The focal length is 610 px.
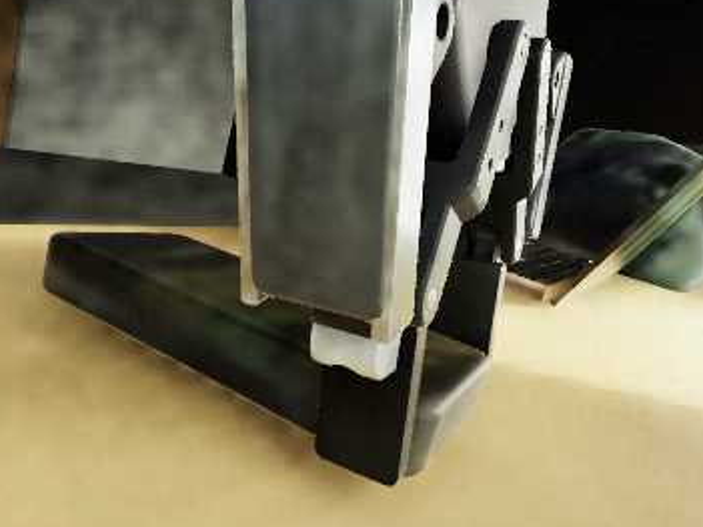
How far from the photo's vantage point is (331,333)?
0.12 metres

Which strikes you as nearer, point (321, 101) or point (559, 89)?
point (321, 101)

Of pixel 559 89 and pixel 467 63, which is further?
pixel 559 89

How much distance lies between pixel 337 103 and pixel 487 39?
2.08 inches

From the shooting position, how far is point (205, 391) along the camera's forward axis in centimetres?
17.6

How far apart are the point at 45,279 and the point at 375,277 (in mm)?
144

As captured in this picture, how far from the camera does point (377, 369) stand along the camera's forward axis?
11.8cm

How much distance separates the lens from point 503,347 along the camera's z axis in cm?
30.6

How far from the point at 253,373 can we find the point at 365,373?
0.05 metres

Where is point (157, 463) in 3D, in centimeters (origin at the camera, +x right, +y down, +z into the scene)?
(-4.4, 4.5, 13.6)

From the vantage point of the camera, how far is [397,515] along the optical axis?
5.58 inches

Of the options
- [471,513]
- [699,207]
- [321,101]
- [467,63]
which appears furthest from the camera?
[699,207]

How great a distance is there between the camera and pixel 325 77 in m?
0.09

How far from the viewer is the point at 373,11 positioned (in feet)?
0.28

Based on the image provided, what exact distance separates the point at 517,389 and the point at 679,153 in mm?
713

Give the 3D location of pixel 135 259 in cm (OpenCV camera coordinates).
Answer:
(-6.9, -0.1, 19.0)

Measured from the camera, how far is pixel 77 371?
16.7cm
